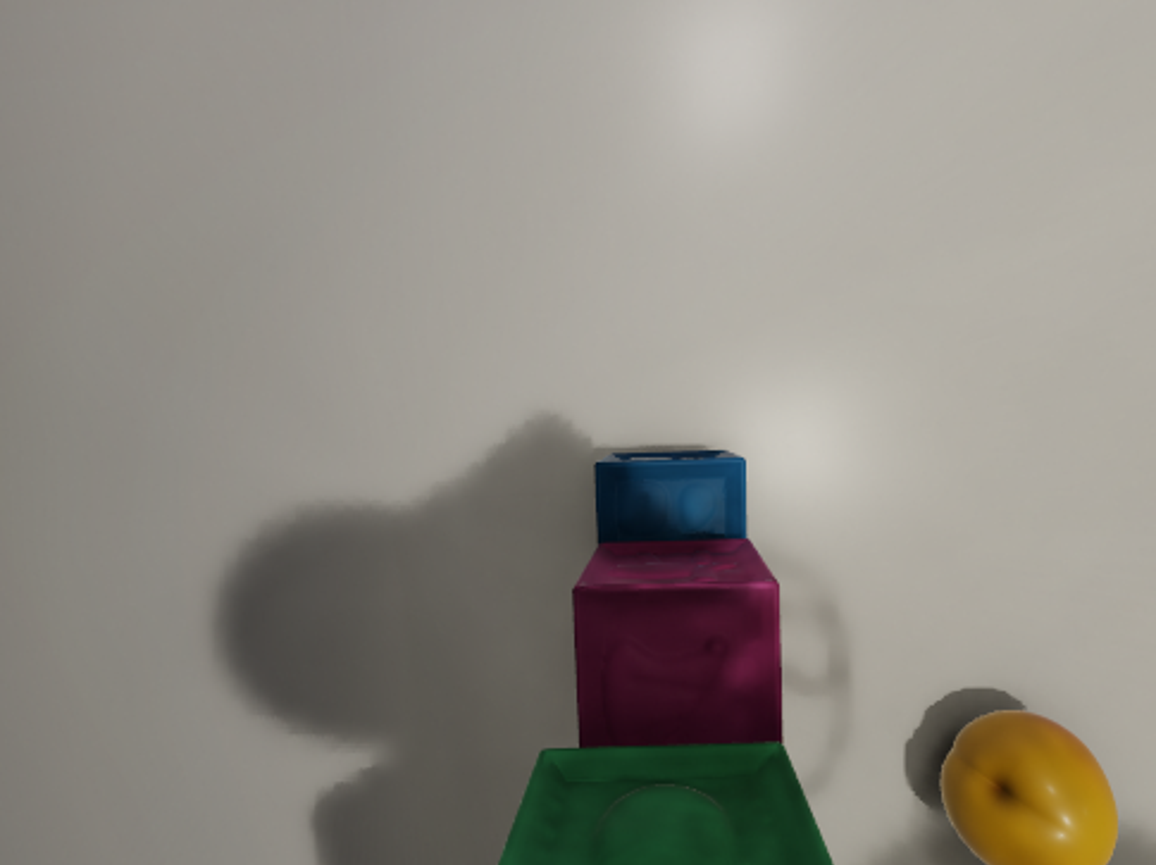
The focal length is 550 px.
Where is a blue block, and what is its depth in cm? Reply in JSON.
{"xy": [680, 480], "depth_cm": 19.7}
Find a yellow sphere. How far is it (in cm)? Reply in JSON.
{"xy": [1004, 792], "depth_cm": 21.1}
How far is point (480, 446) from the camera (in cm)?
24.9
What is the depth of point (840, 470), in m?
0.247
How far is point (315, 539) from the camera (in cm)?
25.3
